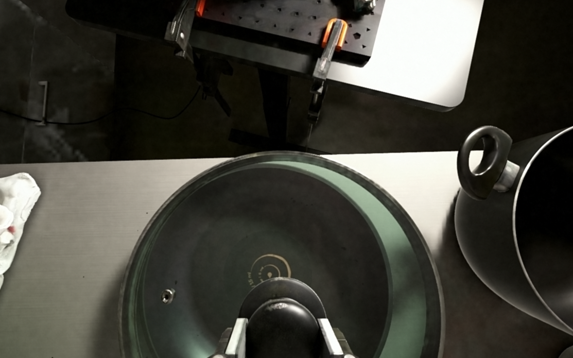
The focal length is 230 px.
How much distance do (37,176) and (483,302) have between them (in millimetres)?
697

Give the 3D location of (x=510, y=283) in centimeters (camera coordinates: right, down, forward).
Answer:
(24.9, 11.7, 26.9)

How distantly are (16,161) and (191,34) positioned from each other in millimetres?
893

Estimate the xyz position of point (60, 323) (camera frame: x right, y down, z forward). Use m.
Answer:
(-0.331, 0.212, 0.328)

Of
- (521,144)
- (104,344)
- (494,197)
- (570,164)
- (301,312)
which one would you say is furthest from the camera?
(570,164)

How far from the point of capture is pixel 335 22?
0.316m

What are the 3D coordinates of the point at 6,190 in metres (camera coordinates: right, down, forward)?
(-0.413, 0.017, 0.327)

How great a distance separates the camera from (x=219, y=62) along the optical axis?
1.348ft

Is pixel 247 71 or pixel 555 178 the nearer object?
pixel 555 178

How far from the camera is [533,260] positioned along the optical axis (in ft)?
1.144

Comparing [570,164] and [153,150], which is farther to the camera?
[153,150]

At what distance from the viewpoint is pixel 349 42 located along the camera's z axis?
0.323m

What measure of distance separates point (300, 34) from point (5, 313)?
0.590 m

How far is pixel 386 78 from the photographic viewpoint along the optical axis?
0.330 m

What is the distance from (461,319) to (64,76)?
1459 mm

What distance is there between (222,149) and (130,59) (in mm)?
781

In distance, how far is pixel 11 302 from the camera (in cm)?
32.9

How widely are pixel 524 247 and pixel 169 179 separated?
21.07 inches

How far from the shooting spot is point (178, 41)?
0.290 metres

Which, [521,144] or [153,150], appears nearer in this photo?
[521,144]

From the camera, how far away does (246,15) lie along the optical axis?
0.327 m

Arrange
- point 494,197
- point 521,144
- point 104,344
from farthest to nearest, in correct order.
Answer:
point 104,344 > point 521,144 > point 494,197

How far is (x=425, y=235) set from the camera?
35.2 centimetres
